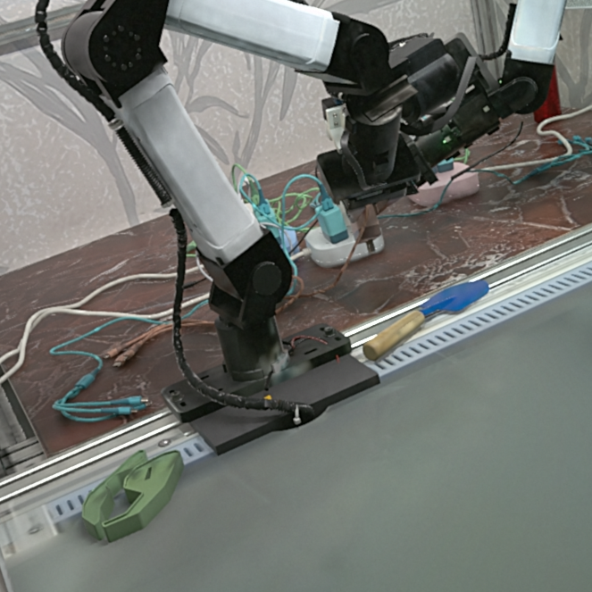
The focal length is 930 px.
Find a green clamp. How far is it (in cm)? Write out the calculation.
Position in the image: (157, 486)
Opposite edges: (89, 534), (180, 453)
Span in pixels = sqrt((180 - 89)^2 + (534 - 453)^2) = 122 px
True span: about 11.3 cm
Depth = focal length * true span / span in pixels = 930 * 11.3 / 122 = 86.1 cm
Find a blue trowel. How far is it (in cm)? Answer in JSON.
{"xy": [443, 301], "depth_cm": 105.5}
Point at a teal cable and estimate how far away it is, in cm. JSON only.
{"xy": [120, 411], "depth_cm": 100.7}
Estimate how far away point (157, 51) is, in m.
0.817
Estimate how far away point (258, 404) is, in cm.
89.6
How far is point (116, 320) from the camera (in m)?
1.251
